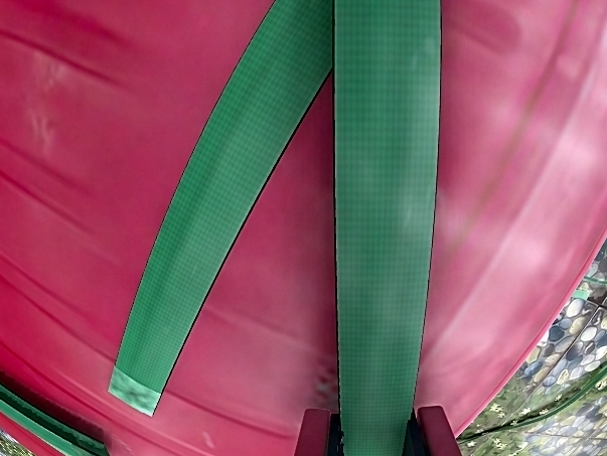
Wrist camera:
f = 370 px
<question>How much distance lies between the surface at (151, 322) and the green strip located at (383, 225), point to point (centimetres)? Just the number.</question>
<answer>6.2</answer>
<question>The surface at (151, 322) — depth (centimetres)? Just the number.</question>
<answer>8.4</answer>
<question>Give me the range from the camera to the green strip located at (383, 225). I need it in centimetres. Just the number.</question>
<answer>5.5</answer>
<question>closer to camera: the surface at (354, 71) or the surface at (317, 439)?</question>
<answer>surface at (354, 71)</answer>
<question>how far the surface at (317, 439) from the surface at (215, 267)
I need it in centimetres. Just the number.</question>
<answer>4.2</answer>
<question>What is the distance between the camera and the surface at (394, 328) (centimetres)? Just the number.</question>
<answer>6.2</answer>
<question>the depth at the surface at (359, 341) (centimetres)? Just the number.</question>
<answer>6.4</answer>
